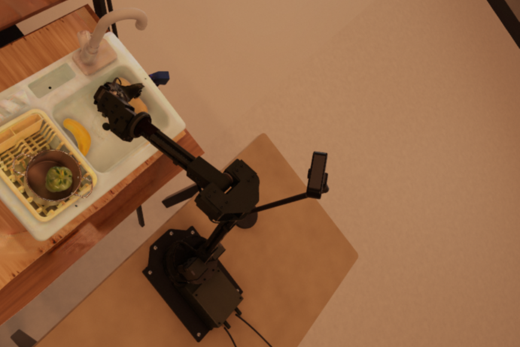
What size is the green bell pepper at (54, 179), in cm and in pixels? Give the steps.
Physical span ~ 4.7 cm
Edges: (45, 179), (71, 179)
Apparent span = 71 - 45 = 26 px
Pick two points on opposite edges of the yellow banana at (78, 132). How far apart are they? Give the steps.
Physical span ~ 7.4 cm
Edges: (69, 118), (89, 149)
Apparent span = sqrt((89 - 69)**2 + (149 - 118)**2) = 37 px
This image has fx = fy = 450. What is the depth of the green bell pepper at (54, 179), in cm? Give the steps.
Distance from the camera = focal length * physical span / apparent span = 450 * 4.7 / 26 = 81.3 cm
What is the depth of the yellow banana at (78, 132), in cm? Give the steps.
Distance from the camera = focal length * physical span / apparent span = 450 * 7.4 / 37 = 90.0 cm
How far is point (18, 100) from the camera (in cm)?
81.4
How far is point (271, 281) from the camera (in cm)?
110.5
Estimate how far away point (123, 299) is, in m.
0.93
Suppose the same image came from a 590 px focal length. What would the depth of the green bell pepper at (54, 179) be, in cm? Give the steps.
Distance from the camera = focal length * physical span / apparent span = 590 * 4.7 / 26 = 106.7 cm
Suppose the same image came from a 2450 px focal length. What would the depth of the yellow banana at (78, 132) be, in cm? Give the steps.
Distance from the camera = focal length * physical span / apparent span = 2450 * 7.4 / 37 = 490.0 cm
